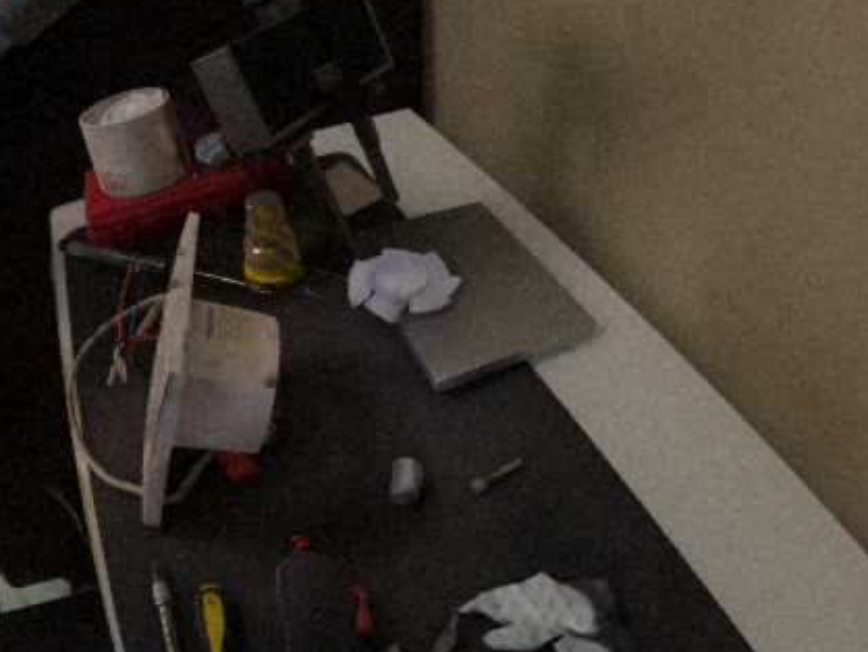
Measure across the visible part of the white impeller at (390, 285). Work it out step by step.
True span ≈ 9.1 cm
Edges: (348, 298), (446, 268)
Span in the image = sqrt((446 - 348)^2 + (298 - 268)^2) = 102 px
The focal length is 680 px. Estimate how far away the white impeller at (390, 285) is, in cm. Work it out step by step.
Distance = focal length * true span / span in the image = 680 * 9.1 / 102 = 60.7 cm
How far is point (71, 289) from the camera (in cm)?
63.1
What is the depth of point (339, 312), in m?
0.588
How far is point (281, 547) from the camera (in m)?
0.423
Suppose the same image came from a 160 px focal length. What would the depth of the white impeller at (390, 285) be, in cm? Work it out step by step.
Distance = focal length * true span / span in the image = 160 * 9.1 / 102 = 14.3 cm
